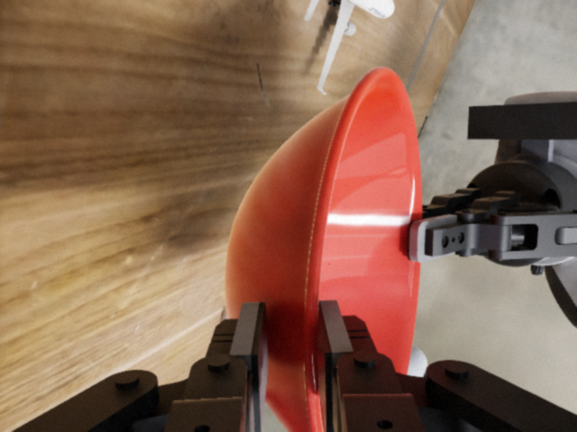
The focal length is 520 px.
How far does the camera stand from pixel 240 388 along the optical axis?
104 millimetres

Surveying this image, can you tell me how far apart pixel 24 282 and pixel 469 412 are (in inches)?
6.33

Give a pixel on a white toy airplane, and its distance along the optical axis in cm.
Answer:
(382, 7), 34.0 cm

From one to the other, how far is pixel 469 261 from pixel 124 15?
76.0 centimetres

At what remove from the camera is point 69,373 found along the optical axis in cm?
24.2

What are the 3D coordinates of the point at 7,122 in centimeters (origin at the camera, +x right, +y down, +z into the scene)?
(-8.4, -2.8, 15.6)

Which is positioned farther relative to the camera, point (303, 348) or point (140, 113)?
point (140, 113)

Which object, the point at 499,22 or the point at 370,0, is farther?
the point at 499,22

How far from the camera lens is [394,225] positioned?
0.279 metres

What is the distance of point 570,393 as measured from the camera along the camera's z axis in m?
0.812

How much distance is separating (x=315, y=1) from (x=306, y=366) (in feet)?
0.629

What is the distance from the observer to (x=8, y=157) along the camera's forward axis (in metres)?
0.162

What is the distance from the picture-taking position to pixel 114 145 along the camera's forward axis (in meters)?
0.202

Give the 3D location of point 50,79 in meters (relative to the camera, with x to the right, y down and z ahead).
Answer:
(-0.074, -0.043, 0.163)

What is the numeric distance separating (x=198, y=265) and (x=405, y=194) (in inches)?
5.12

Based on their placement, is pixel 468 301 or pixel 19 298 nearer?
pixel 19 298

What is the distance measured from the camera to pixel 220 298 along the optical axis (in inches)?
14.59

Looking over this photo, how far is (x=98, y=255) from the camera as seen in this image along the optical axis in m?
0.223
